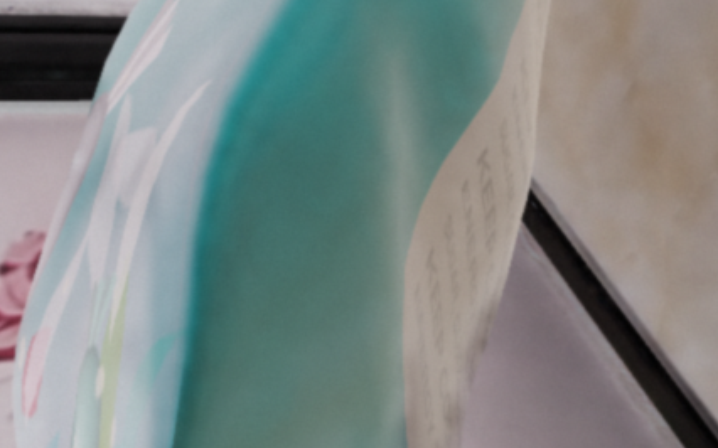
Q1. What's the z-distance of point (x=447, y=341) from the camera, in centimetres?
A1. 7.0 centimetres

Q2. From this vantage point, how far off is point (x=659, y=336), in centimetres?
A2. 32.0 centimetres

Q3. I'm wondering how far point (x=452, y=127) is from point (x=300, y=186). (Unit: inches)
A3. 0.9 inches

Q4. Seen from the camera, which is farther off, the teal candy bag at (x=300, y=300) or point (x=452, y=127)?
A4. point (x=452, y=127)

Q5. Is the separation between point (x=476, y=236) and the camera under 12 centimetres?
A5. yes

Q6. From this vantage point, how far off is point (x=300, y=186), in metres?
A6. 0.046 metres

